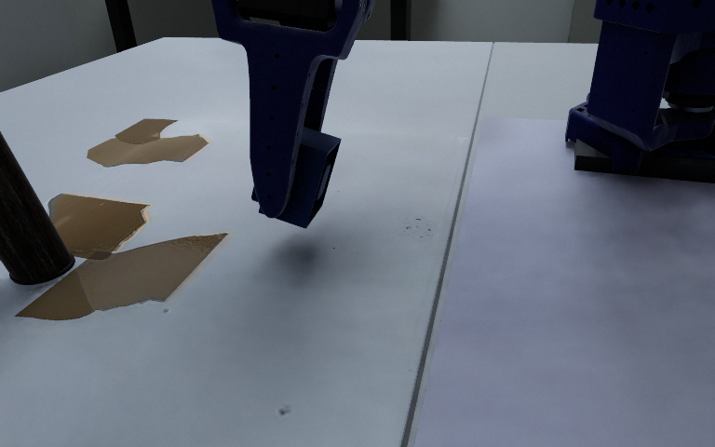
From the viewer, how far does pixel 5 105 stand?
0.44 metres

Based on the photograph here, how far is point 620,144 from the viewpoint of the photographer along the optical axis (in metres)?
0.27

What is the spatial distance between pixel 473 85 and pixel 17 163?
34.8cm

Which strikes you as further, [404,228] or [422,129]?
[422,129]

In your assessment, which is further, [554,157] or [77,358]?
[554,157]

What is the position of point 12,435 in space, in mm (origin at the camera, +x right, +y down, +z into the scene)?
(-95, 58, 150)

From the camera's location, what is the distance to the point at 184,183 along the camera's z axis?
29.5 cm

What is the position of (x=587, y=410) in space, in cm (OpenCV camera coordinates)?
(6.2, 5.0, 14.8)

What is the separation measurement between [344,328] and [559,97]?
30.5 centimetres

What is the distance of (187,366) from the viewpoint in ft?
0.56

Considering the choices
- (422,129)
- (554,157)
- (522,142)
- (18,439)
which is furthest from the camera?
(422,129)

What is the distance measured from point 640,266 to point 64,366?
204 mm

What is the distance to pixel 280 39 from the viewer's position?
0.17 m

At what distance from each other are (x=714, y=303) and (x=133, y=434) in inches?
7.43

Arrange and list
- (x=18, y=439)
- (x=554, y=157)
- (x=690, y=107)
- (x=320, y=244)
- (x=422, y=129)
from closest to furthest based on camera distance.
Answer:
(x=18, y=439), (x=320, y=244), (x=690, y=107), (x=554, y=157), (x=422, y=129)

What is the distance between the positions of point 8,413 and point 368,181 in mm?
187

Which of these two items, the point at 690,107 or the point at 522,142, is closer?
the point at 690,107

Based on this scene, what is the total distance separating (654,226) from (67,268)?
0.24 metres

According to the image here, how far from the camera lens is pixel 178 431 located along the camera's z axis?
15.0 cm

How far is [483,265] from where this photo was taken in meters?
0.21

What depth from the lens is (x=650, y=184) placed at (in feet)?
0.88

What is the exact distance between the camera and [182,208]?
26.9 cm

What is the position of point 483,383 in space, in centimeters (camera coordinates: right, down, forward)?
(3.6, 4.6, 15.8)
